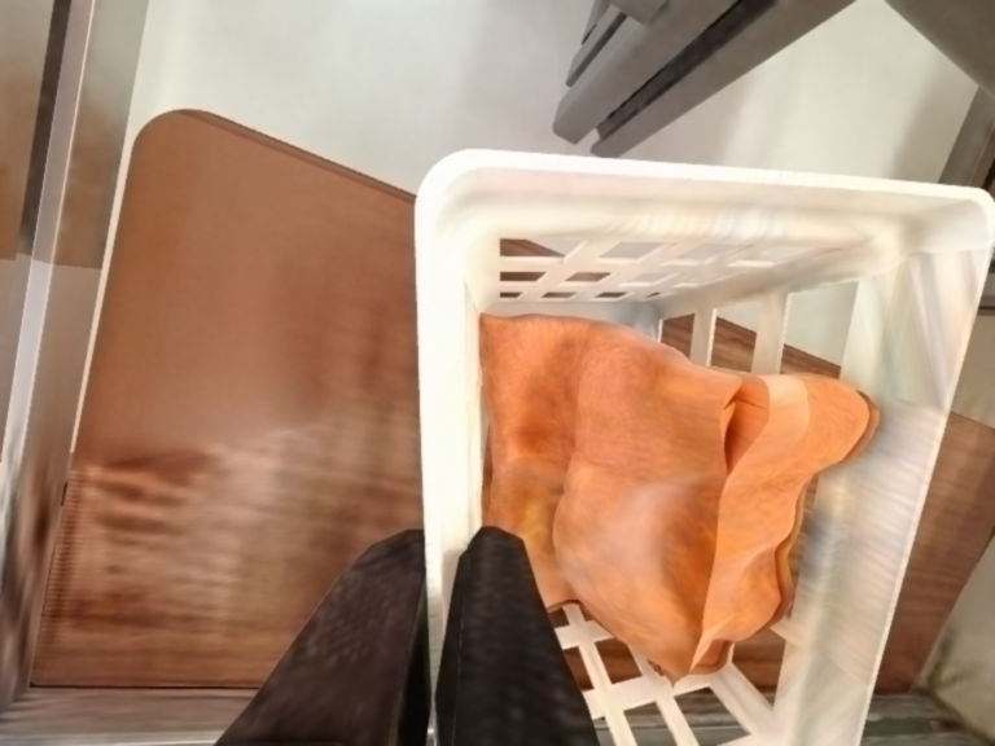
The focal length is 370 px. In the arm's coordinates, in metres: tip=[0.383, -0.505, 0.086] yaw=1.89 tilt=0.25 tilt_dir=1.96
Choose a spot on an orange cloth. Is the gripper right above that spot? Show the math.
Orange cloth: at (691, 535)
Going straight down, the gripper lands at: (431, 465)
Offset right in the image ≈ 0.055 m
Offset up in the image ≈ 0.002 m
Image right, in the arm's axes = (cos(yaw), sin(yaw)) = (cos(1.89), sin(1.89)) = (-0.314, 0.949)
Image up, in the arm's axes = (-sin(yaw), cos(yaw)) = (-0.949, -0.314)
Move = offset right * image right + offset up * image up = 0.055 * (-0.314, 0.949) + 0.002 * (-0.949, -0.314) = (-0.019, 0.052) m
Goal = tip + move = (0.383, -0.505) + (-0.019, 0.052) = (0.364, -0.453) m
Distance to move = sqrt((-0.019)^2 + 0.052^2) = 0.055 m
Lined up (within 0.02 m)? 0.055 >= 0.02, so no
